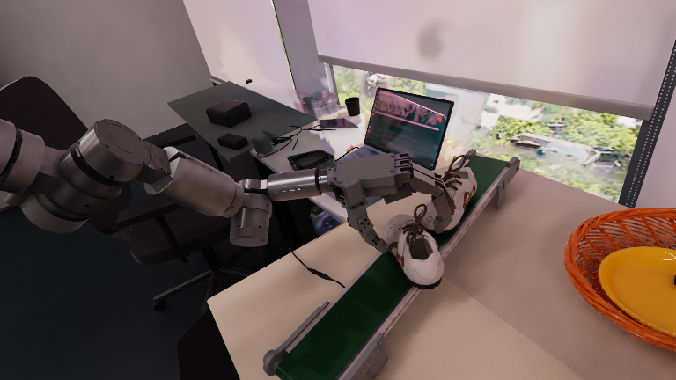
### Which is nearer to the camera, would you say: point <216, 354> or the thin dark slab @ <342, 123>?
point <216, 354>

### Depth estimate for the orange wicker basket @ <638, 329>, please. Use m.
0.47 m

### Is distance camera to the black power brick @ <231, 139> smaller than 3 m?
yes

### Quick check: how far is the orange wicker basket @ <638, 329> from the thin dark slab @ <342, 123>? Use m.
1.32 m

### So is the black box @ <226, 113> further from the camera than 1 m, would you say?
yes

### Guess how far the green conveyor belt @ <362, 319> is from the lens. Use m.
0.57 m

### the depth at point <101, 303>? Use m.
1.87 m

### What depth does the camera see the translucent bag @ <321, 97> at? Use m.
1.88 m

